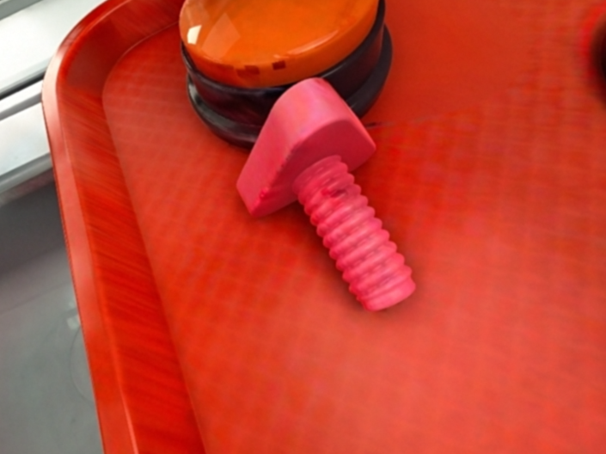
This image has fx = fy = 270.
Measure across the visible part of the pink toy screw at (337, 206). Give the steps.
Physical size ~ 5.7 cm
Edges: (266, 119), (409, 294)
Size in pixels = sqrt((409 - 266)**2 + (294 - 119)**2) = 226 px
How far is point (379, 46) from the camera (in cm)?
9.7
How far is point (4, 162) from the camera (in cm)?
14.5
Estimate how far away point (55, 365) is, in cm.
16.3
